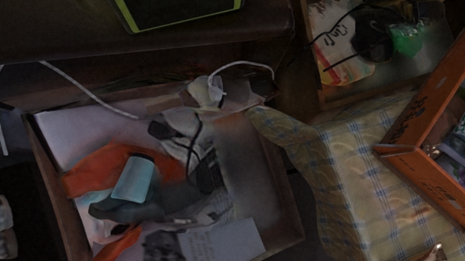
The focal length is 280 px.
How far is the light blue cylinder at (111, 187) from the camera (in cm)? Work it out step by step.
Actual size ~ 12.8 cm
Endpoints: (106, 145), (115, 221)
Apparent size = sqrt((115 - 106)**2 + (221 - 145)**2) = 77 px
Distance = focal length * actual size / apparent size = 280 * 12.8 / 77 = 46.5 cm
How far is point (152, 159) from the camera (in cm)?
46.9
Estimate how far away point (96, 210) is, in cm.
42.5
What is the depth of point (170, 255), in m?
0.459
